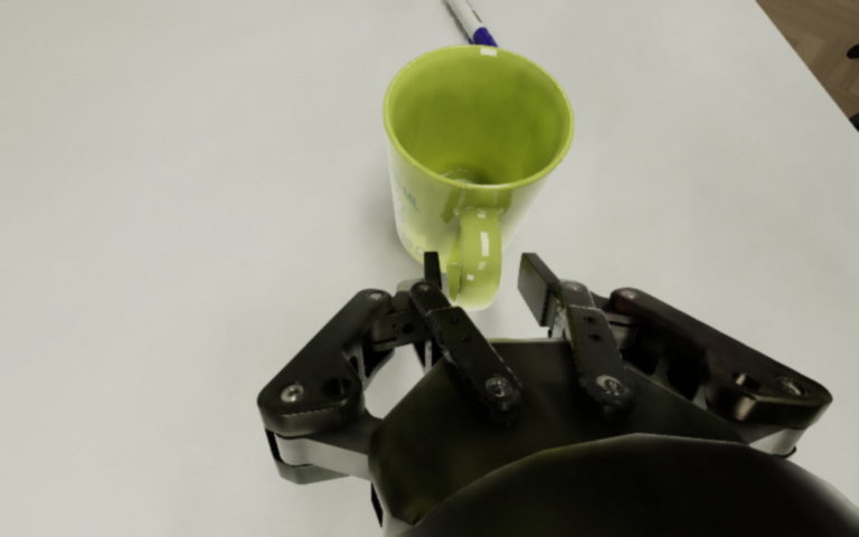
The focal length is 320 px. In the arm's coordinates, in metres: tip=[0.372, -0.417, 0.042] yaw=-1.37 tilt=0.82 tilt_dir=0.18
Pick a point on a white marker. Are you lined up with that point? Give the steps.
White marker: at (472, 17)
Going straight down, the gripper lands at: (471, 281)
Offset right in the image ≈ 0.018 m
Offset up in the image ≈ 0.258 m
Image right, in the arm's axes = (cos(yaw), sin(yaw)) = (cos(-1.37), sin(-1.37)) = (0.199, -0.980)
Image up, in the arm's axes = (-sin(yaw), cos(yaw)) = (0.980, 0.199)
Move = offset right × image right + offset up × image up = 0.018 × (0.199, -0.980) + 0.258 × (0.980, 0.199) = (0.256, 0.034) m
Target = tip + move = (0.372, -0.417) + (0.256, 0.034) = (0.628, -0.383) m
Length of the move = √(0.256² + 0.034²) = 0.258 m
Lined up (within 0.02 m)? 0.258 ≥ 0.02, so no
